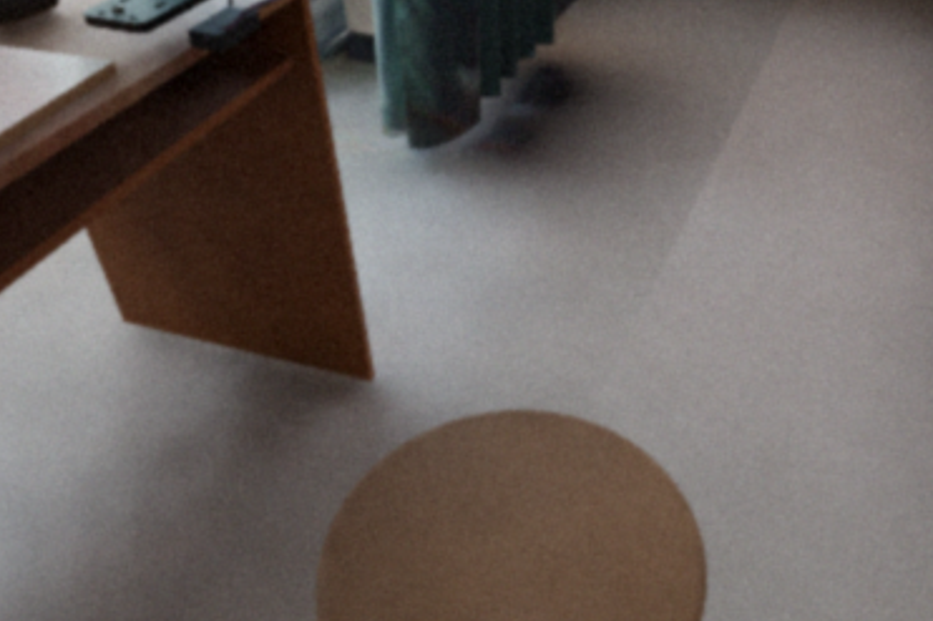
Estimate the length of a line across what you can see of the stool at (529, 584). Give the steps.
True size ≈ 31.1 cm
Opposite edges: (316, 584), (706, 584)
Size in the image = 706 − 316 = 390 px
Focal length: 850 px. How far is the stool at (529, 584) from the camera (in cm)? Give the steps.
Depth = focal length × true size / size in the image = 850 × 31.1 / 390 = 67.8 cm
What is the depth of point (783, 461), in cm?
134.2
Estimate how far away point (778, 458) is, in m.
1.346
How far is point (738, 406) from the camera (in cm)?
143.2
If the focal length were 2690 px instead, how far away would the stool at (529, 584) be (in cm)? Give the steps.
Depth = focal length × true size / size in the image = 2690 × 31.1 / 390 = 214.5 cm
